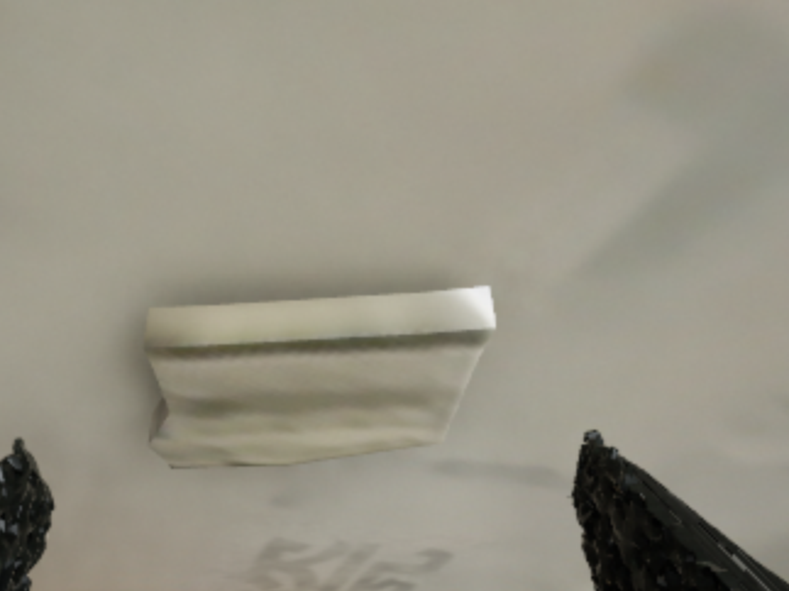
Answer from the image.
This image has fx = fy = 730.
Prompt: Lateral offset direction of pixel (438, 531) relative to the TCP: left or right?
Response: right

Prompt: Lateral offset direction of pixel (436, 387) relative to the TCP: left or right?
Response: right

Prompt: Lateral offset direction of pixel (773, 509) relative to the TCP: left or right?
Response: right

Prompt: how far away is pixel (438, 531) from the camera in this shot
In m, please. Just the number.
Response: 0.260

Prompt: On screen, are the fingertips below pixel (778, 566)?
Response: no

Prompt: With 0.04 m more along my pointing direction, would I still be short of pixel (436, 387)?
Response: no

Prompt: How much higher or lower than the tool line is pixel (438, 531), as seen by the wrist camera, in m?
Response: 0.128 down

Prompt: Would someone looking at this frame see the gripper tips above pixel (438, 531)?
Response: yes

